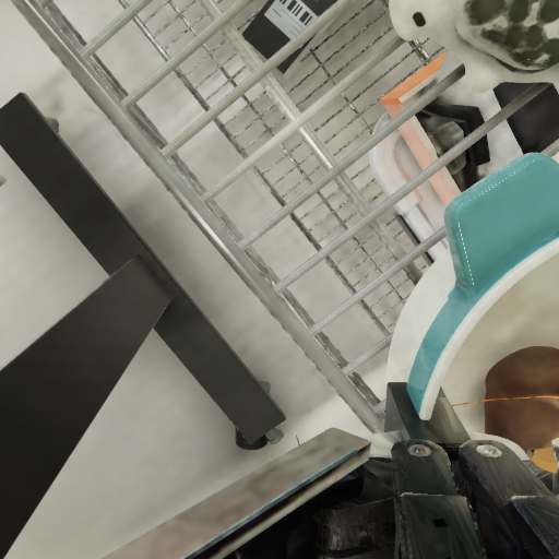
I want to know how far point (455,515) is from the camera. Answer in millimetres. Reply in plain English.
Looks like 92 millimeters.
I want to know how far point (128,19) is from the camera. Answer in millimetres. Reply in plain English.
Looks like 183 millimeters.
I want to know how far point (52,495) is from the camera. Answer in millimetres. Reply in plain English.
Looks like 1014 millimeters.
I want to know how far point (516,462) is from the camera. Answer in millimetres. Reply in plain English.
Looks like 115 millimeters.
I want to know how far point (525,418) is from the camera. Answer in millimetres. Reply in plain English.
Looks like 181 millimeters.
I want to know how far point (276,103) is from the camera. Answer in millimetres. Reply in plain English.
Looks like 192 millimeters.
How far away does point (234,344) sit from the point where this was shot in millimetres? Reply in plain English.
The depth is 957 millimeters.
